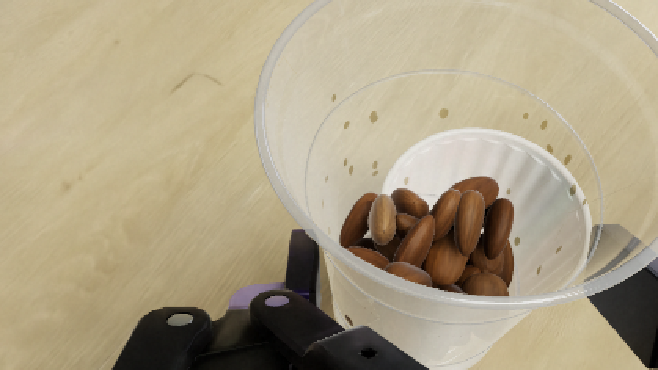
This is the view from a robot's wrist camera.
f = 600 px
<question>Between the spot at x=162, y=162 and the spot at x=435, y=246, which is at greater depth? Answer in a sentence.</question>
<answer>The spot at x=162, y=162 is the farther one.</answer>
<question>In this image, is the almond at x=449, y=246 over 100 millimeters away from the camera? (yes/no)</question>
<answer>Yes</answer>
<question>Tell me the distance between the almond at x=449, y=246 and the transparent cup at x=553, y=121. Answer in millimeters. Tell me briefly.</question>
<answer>Close to 51 millimeters.</answer>
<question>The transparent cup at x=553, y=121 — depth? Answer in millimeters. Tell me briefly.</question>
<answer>Estimated at 178 millimeters.</answer>
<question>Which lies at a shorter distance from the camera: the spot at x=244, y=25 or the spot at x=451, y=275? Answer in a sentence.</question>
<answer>I'd say the spot at x=451, y=275.</answer>
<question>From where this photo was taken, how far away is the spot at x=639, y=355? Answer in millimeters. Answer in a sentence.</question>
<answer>The depth is 135 millimeters.</answer>
